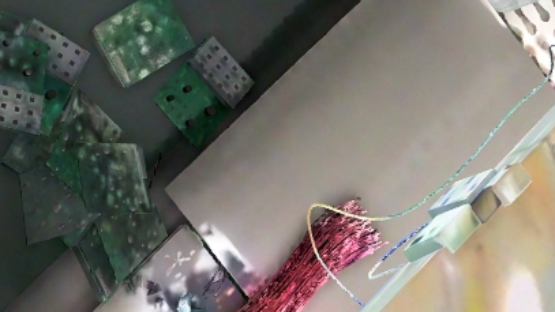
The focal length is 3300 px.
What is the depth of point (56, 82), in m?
2.617
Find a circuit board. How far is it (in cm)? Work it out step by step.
Position in the image: (227, 81)
Edges: (178, 69), (227, 112)
Size in the image = √((227 - 178)² + (112 - 69)²) = 65 px
True size ≈ 5.6 cm
Distance from the camera = focal length × true size / size in the image = 3300 × 5.6 / 65 = 284.3 cm
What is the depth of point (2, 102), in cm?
257.0
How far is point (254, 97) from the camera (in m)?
2.735
